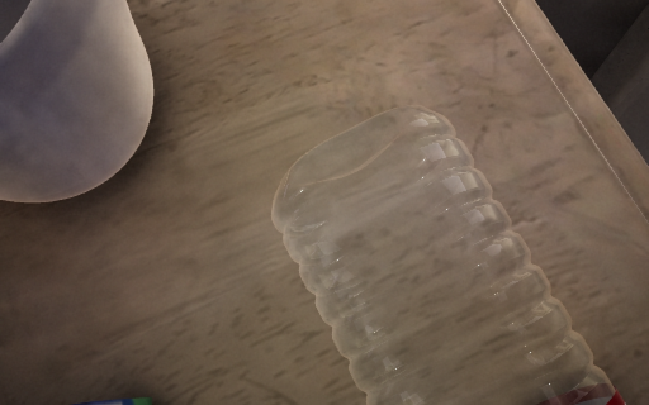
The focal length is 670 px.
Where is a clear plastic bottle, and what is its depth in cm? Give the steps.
Location: (358, 195)
Edge pixels: (341, 355), (524, 242)
Apparent span = √((524 − 341)² + (355 − 242)²) = 215 px
Real span ≈ 6.0 cm
Distance = focal length × real span ÷ apparent span = 670 × 6.0 ÷ 215 = 18.7 cm
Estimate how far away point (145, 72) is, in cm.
21.9
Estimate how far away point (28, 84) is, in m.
0.151
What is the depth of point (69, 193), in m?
0.221
